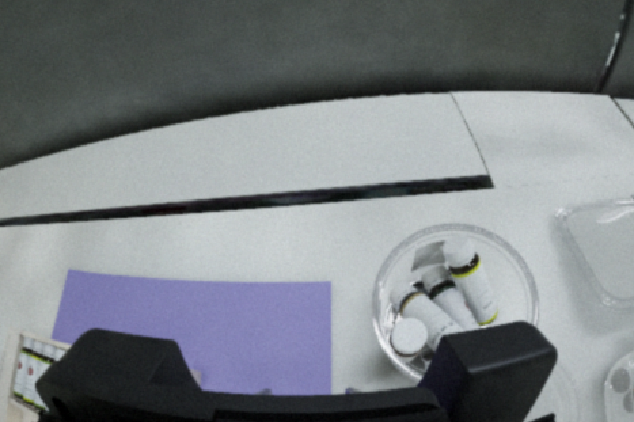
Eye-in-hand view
Ignoring sideways offset, the white bottle at (485, 311) is ahead of the fingertips along the gripper's pointing direction by 6.9 cm.
Ignoring sideways offset, the spot at (303, 379) is ahead of the fingertips along the gripper's pointing direction by 7.8 cm.
Ignoring sideways offset, the spot at (369, 257) is ahead of the fingertips along the gripper's pointing direction by 15.7 cm.
For alignment with the white bottle at (485, 311), the direction of travel is right.
The horizontal offset in the image from the tool tip to the spot at (369, 257) is 5.9 cm to the right.
